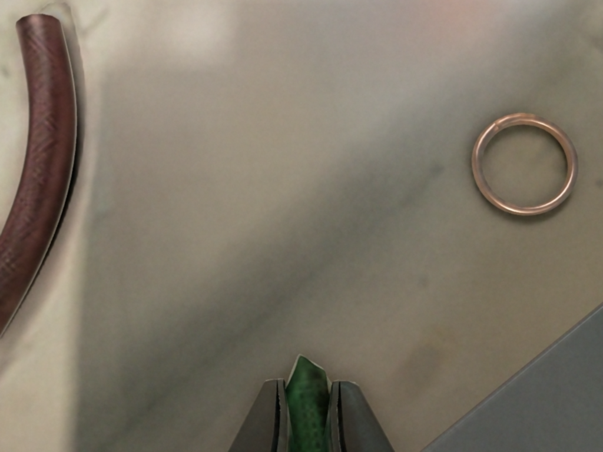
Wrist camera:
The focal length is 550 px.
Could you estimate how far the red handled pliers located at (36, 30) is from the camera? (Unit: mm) 111 mm
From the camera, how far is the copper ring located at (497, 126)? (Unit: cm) 10.9 cm
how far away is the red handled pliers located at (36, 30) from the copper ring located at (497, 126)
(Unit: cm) 9.5 cm
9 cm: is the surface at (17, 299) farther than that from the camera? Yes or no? Yes
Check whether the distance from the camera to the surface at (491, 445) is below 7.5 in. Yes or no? Yes
